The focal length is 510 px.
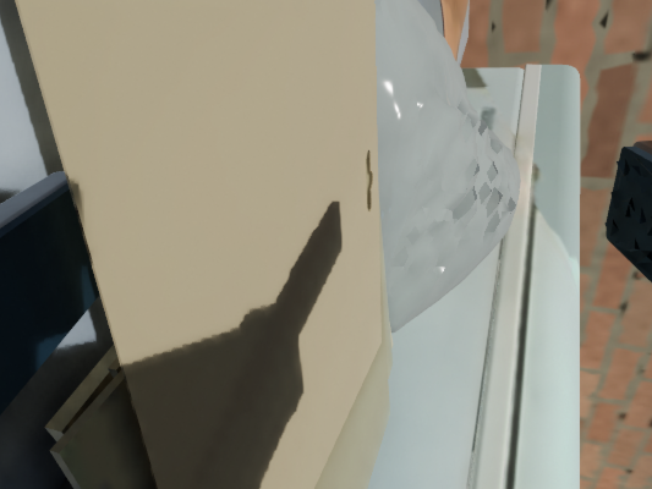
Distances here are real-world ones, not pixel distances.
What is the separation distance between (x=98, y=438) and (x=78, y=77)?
0.198ft

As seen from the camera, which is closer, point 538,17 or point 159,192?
point 159,192

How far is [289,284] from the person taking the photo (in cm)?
15.6

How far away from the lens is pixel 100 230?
8.4cm

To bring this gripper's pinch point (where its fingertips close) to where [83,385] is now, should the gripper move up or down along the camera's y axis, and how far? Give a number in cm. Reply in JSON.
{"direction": "down", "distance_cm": 3.8}

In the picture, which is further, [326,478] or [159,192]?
[326,478]

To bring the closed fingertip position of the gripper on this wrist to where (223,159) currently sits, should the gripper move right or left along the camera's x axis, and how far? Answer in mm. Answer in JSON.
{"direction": "left", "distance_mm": 29}

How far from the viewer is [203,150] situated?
10.8cm

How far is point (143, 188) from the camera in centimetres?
9.3

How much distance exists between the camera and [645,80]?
0.831m

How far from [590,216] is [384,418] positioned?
90.0 cm

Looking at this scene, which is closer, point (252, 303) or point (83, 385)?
point (83, 385)

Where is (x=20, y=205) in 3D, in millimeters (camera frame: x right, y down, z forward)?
(-47, -6, 82)

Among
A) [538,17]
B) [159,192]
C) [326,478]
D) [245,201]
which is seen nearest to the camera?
[159,192]

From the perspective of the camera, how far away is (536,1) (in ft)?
2.654

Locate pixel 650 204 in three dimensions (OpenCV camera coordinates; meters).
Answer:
(0.053, -0.006, 0.081)

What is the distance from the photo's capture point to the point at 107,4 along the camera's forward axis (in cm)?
8.1

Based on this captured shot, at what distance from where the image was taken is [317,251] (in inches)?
6.87

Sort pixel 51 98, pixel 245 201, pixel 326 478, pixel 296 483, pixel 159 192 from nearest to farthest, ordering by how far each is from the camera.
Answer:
pixel 51 98 → pixel 159 192 → pixel 245 201 → pixel 296 483 → pixel 326 478

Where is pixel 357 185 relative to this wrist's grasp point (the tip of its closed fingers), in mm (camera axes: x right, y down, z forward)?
(7, -17, 112)

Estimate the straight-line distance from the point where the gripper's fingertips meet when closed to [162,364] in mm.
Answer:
49

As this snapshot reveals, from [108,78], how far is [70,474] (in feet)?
0.213

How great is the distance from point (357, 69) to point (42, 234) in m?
0.144

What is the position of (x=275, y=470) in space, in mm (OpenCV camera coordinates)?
(-15, 70, 160)

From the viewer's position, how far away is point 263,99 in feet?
0.425

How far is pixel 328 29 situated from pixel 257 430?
124 mm

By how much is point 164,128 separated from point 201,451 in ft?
0.238
